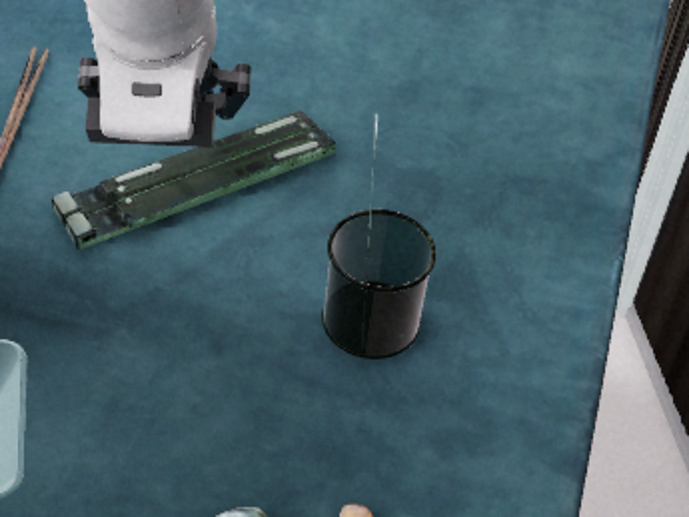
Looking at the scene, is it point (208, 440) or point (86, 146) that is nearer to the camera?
point (208, 440)

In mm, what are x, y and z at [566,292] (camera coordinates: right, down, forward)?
(199, 30, 1221)

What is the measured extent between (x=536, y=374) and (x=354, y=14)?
0.50m

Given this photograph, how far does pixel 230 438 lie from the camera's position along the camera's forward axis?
1088mm

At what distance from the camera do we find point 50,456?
1063 mm

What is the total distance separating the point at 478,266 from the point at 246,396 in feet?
0.84

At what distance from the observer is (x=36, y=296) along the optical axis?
1167 mm

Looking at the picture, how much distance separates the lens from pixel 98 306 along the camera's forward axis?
1.17 metres

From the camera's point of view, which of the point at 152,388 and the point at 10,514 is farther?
the point at 152,388

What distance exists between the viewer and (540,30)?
4.824ft

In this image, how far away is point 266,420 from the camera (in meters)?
1.10

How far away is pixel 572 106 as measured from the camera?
1391 mm

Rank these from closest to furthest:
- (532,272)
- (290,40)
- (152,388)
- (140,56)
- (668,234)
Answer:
1. (140,56)
2. (152,388)
3. (532,272)
4. (290,40)
5. (668,234)

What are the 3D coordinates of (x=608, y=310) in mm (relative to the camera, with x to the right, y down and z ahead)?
(234, 46, 1211)

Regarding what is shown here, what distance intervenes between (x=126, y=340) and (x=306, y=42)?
1.416 feet

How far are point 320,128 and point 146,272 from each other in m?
0.24

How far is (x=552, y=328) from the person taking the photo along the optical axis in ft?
3.91
